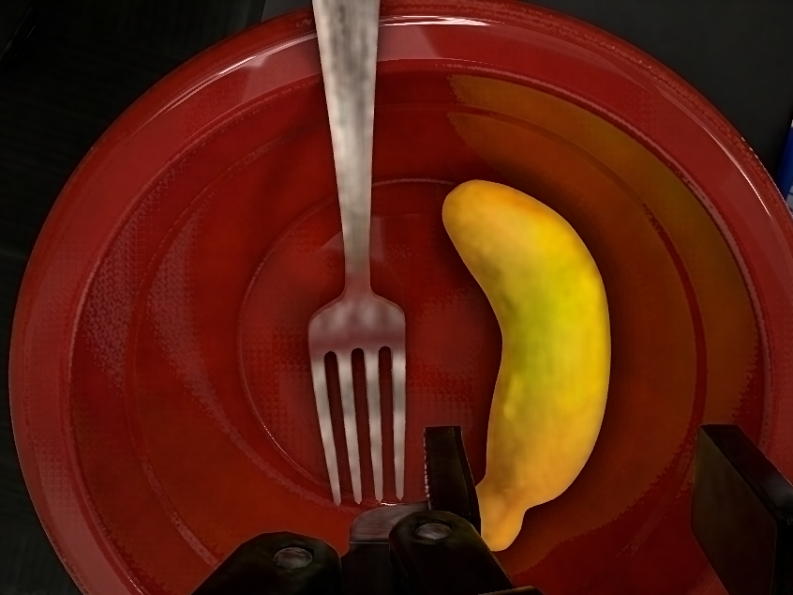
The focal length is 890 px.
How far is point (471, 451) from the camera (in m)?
0.25
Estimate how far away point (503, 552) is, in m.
0.24
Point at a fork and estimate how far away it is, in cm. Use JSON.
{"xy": [350, 98], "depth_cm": 17.1}
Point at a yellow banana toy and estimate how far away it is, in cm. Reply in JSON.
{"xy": [557, 372], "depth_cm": 21.1}
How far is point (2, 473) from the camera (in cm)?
105.2
